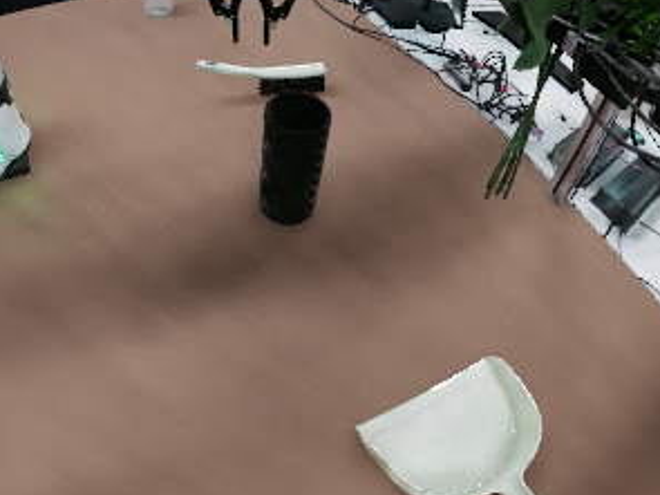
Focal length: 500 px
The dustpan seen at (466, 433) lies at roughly 0.631 m from the camera.
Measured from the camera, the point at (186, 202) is 0.799 m away.
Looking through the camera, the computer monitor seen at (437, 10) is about 1.379 m away.
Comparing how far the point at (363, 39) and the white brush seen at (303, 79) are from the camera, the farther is the point at (363, 39).
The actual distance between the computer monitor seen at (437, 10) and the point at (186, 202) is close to 1.036 m.
